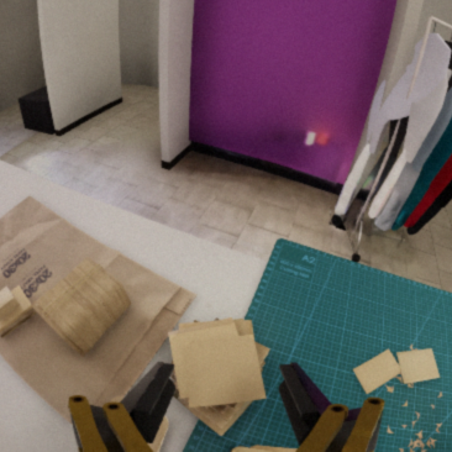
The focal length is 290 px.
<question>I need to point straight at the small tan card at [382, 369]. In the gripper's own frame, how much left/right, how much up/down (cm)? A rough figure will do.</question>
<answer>16 cm right, 4 cm down</answer>
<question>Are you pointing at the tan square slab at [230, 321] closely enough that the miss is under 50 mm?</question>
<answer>Yes</answer>
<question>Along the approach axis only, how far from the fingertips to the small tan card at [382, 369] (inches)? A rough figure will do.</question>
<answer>3 in</answer>
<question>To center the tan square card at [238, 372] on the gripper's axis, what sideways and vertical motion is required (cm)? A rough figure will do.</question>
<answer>1 cm right, 1 cm down</answer>
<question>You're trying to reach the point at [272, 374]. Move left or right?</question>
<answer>Right</answer>
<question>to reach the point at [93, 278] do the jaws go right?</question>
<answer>No</answer>
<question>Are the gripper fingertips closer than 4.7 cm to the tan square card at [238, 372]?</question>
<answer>Yes</answer>
